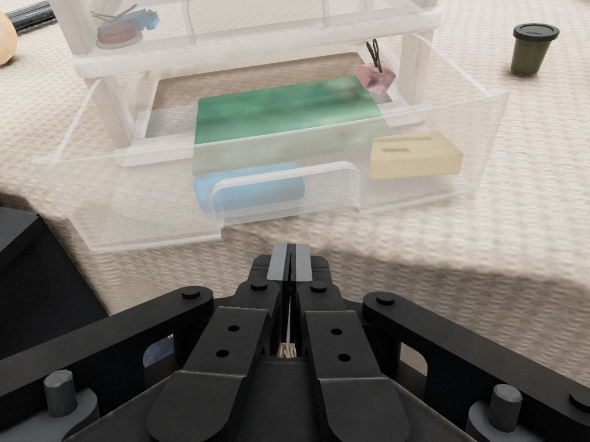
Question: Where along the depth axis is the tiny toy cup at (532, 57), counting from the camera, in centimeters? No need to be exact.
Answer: That's 30 cm.

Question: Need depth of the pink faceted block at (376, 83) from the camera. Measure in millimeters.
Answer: 279 mm or so.

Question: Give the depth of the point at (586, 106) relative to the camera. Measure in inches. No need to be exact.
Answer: It's about 11 in away.

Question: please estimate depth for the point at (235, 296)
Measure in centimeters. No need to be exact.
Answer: The depth is 11 cm.

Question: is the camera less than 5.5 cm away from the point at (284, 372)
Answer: Nope

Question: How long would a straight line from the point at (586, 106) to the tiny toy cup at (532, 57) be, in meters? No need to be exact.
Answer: It's about 0.06 m.

